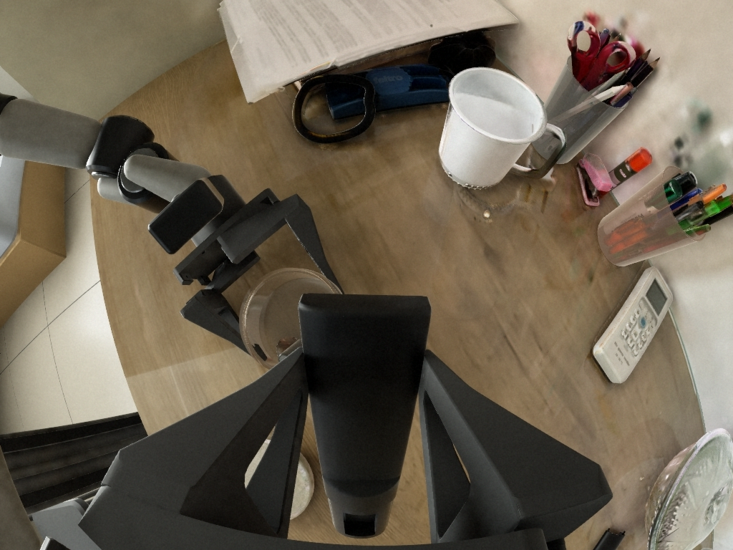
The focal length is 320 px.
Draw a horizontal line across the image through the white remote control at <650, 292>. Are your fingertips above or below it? below
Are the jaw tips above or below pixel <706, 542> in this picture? above
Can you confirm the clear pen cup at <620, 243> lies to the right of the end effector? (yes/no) yes
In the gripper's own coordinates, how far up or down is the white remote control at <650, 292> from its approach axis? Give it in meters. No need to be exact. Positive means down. 0.05
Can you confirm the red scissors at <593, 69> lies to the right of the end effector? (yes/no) yes
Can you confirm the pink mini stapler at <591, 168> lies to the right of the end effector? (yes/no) yes
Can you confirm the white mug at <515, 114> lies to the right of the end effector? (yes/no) yes
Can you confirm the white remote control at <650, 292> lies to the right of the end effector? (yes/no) yes
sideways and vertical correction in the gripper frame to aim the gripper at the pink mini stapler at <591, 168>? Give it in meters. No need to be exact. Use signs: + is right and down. 0.24, -0.06
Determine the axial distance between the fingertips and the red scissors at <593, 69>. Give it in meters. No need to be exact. 0.18
